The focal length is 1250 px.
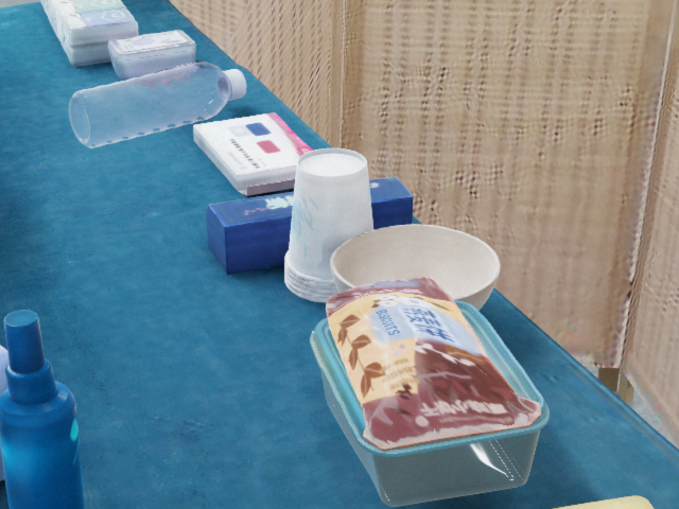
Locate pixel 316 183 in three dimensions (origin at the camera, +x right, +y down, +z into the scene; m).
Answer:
(-0.017, -0.051, 0.914)

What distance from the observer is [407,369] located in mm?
714

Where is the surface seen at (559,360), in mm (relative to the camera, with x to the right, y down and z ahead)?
(154, 74, 877)

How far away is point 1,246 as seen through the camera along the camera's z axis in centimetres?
102.9

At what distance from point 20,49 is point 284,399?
80.3 cm

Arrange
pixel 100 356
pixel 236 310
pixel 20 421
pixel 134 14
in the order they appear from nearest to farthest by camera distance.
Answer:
pixel 20 421
pixel 100 356
pixel 236 310
pixel 134 14

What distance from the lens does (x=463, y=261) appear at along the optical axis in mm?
934

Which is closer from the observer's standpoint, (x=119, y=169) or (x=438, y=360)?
(x=438, y=360)

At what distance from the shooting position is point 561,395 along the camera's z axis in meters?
0.839

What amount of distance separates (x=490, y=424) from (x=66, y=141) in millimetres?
668

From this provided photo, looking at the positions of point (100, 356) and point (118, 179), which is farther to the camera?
point (118, 179)

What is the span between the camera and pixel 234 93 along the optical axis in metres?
1.276

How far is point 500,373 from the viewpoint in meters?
0.737

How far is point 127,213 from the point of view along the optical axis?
1.084 metres

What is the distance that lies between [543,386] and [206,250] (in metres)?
0.316

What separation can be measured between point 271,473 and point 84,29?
2.582 feet

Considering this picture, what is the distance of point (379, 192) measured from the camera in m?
1.020
